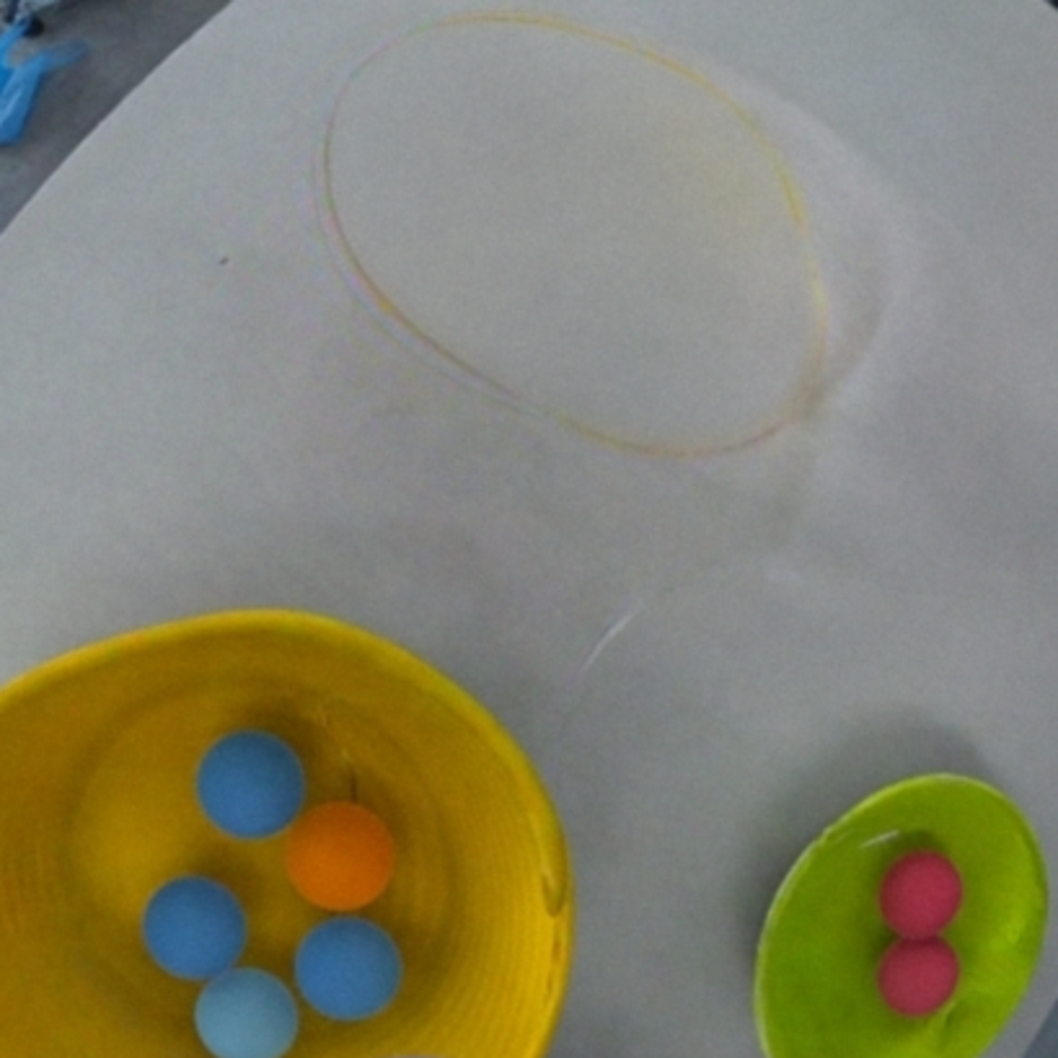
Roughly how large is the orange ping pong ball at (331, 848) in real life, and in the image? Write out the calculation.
Actual size ≈ 3.8 cm
Edge pixels: (300, 817), (377, 894)
Apparent size = √((377 - 300)² + (894 - 817)²) = 109 px
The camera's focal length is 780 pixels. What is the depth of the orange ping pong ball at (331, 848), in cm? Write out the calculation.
Distance from the camera = focal length × actual size / apparent size = 780 × 3.8 / 109 = 27.2 cm
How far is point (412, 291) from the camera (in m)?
0.317
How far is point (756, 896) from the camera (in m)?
0.301
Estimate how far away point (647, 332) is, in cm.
32.0
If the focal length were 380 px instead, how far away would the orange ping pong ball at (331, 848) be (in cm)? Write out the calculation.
Distance from the camera = focal length × actual size / apparent size = 380 × 3.8 / 109 = 13.2 cm
